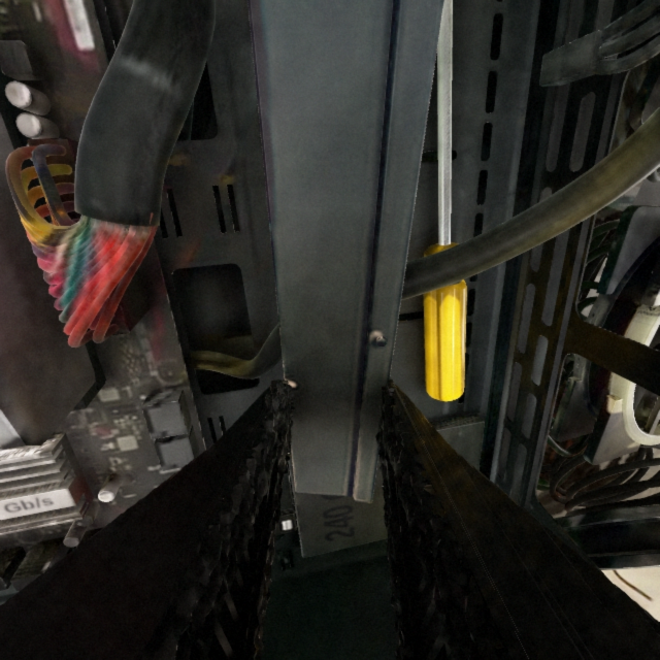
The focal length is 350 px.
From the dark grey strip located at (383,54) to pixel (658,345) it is twenty centimetres.
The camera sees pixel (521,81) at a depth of thirteen centimetres.
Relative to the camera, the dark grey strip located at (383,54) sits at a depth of five centimetres.
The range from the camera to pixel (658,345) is seventeen centimetres.
